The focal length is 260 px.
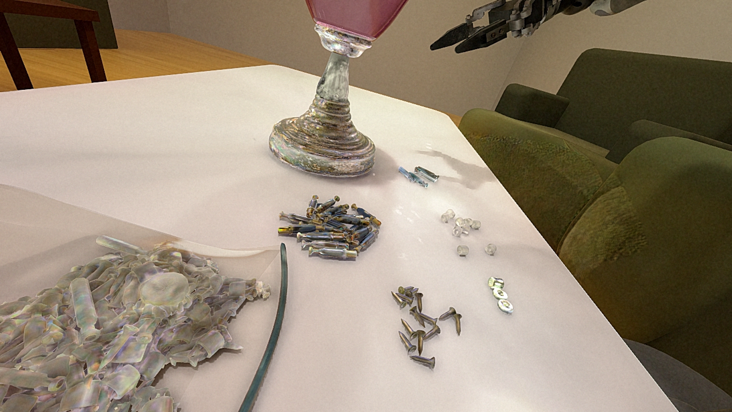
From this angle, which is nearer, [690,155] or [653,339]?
[690,155]

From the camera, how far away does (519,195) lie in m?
1.238

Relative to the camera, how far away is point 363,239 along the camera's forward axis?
235 mm

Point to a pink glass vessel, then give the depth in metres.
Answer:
(347, 36), 0.286 metres

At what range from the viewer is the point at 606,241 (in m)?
0.822

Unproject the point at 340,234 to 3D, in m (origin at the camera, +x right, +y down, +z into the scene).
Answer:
(-0.022, 0.024, 0.222)

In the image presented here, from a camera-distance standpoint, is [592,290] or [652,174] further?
[592,290]

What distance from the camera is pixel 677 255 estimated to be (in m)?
0.684

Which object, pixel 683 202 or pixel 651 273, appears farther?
pixel 651 273

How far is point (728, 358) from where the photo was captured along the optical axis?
0.631m

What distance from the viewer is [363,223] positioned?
0.805 feet

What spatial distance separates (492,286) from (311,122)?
282 mm

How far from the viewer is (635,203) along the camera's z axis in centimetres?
76.2

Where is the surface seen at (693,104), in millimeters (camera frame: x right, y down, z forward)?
(1447, -449, 1144)

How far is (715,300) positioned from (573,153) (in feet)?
2.004

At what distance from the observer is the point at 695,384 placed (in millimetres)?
461

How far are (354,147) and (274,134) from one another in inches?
4.19

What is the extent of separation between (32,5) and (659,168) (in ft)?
7.012
